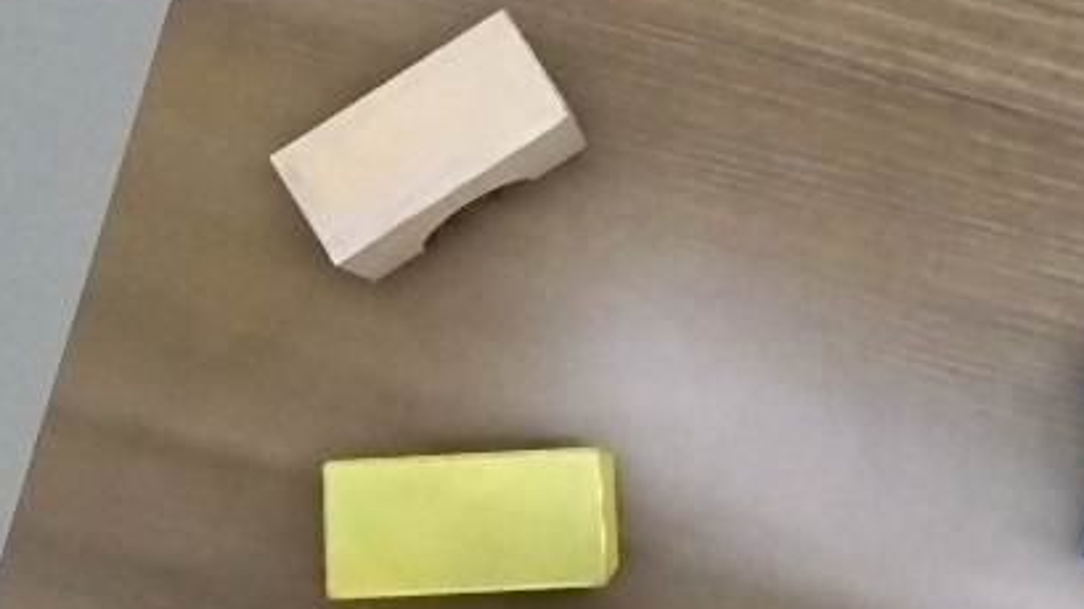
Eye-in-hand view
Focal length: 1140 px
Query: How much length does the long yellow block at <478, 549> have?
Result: I make the long yellow block at <478, 549> about 6.3 cm.
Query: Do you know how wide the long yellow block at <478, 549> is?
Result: My estimate is 3.0 cm.
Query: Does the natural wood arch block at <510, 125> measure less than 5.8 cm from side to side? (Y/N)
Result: Y
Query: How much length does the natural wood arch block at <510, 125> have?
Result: It's 6.2 cm long.
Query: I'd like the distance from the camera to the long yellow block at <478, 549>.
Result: 24.5 cm from the camera.
